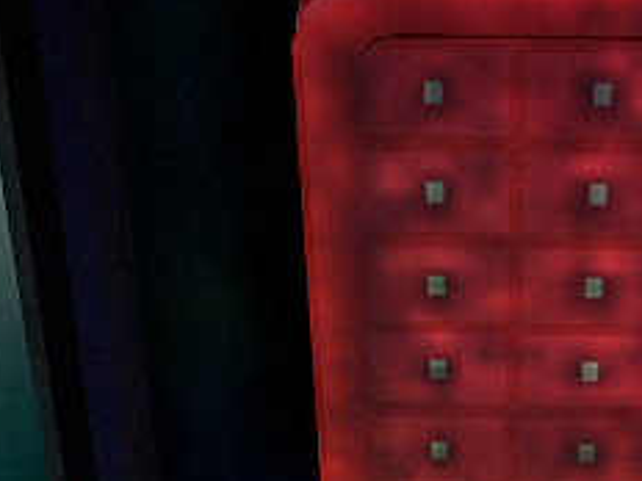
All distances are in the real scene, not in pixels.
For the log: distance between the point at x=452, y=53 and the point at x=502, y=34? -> ~4 millimetres.
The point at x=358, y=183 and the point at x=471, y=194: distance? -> ~10 millimetres.
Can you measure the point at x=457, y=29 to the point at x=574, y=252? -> ~25 millimetres.
